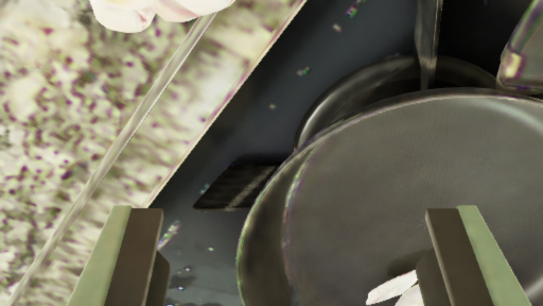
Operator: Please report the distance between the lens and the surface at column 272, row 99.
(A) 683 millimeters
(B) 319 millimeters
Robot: B
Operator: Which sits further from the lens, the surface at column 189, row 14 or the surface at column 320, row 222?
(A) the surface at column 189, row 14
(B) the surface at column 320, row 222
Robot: B
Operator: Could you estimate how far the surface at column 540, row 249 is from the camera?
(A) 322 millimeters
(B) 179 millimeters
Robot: A
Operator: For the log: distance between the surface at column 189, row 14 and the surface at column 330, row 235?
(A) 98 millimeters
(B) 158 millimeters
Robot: B
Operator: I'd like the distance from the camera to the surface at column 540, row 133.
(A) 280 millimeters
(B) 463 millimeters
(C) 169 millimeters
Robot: A
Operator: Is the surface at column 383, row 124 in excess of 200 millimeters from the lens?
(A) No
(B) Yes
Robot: B
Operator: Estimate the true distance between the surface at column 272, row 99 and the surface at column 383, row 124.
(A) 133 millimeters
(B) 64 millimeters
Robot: B
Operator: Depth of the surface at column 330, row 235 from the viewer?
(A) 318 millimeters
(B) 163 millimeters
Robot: A
